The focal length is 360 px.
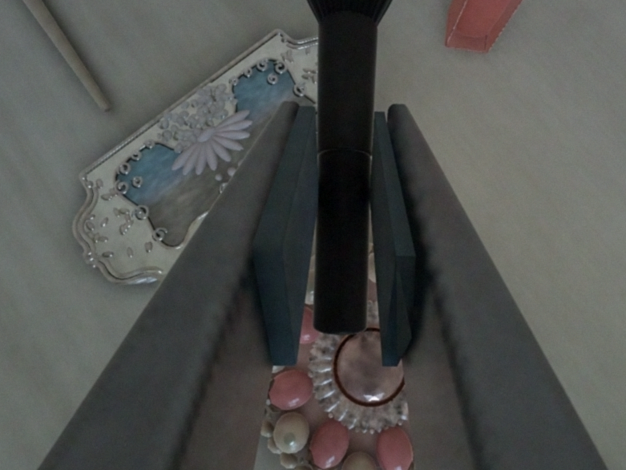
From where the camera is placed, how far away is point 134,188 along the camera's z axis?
14.1 centimetres

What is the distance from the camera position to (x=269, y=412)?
0.121m

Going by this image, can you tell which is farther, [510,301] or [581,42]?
[581,42]

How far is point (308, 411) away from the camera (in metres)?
0.120

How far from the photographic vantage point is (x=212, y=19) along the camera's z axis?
6.36 inches

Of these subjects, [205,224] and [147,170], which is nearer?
[205,224]

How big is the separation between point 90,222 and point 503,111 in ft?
0.561

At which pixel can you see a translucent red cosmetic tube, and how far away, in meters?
(490, 1), 0.120 meters

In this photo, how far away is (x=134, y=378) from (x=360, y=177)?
0.060 m

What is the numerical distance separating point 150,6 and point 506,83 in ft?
0.536

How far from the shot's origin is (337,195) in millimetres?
77

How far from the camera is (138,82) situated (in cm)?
16.1

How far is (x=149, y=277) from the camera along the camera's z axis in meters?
0.136

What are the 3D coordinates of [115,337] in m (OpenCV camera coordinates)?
(-0.073, 0.038, 0.151)

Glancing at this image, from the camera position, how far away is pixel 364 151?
79 mm

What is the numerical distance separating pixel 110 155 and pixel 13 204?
0.051m

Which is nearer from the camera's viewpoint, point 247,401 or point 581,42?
point 247,401

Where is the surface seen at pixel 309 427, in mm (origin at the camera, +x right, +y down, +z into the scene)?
(1, 60, 119)
